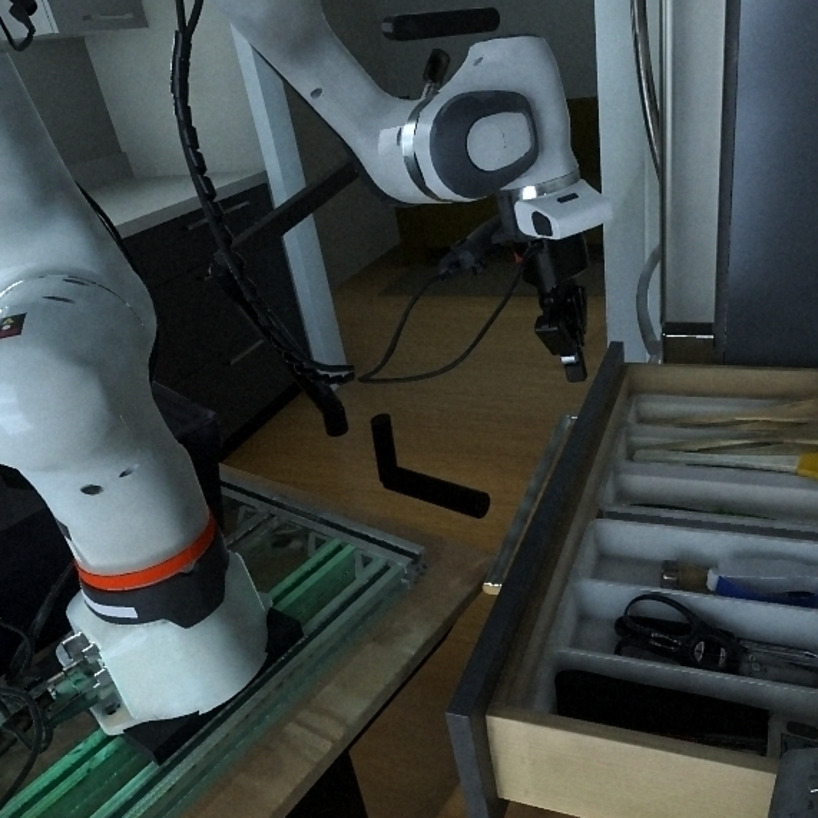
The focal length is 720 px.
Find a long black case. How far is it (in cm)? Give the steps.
Location: (642, 711)
Edges: (556, 689), (767, 732)
Size in pixels = sqrt((767 - 556)**2 + (732 - 689)**2) = 215 px
Actual size ~ 17.3 cm
Depth = focal length * actual size / size in pixels = 720 * 17.3 / 215 = 57.9 cm
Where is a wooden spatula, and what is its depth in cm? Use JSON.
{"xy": [791, 416], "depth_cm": 93.2}
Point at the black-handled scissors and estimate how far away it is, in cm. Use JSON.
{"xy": [762, 666], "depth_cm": 63.2}
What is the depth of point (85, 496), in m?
0.531
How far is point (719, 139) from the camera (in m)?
0.908
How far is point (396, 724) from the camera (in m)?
1.542
